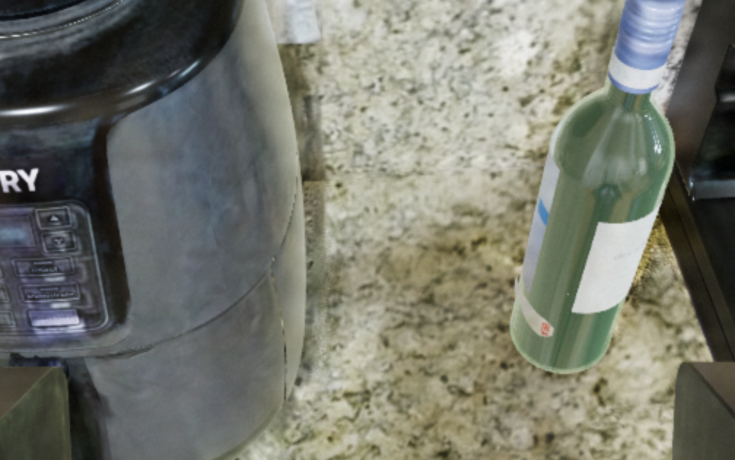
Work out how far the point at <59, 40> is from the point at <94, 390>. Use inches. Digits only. 7.7
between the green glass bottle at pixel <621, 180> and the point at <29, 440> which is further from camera green glass bottle at pixel <621, 180>
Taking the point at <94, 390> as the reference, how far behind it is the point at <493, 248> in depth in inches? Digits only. 10.4
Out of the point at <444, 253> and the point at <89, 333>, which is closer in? point at <89, 333>
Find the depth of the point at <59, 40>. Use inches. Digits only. 19.3
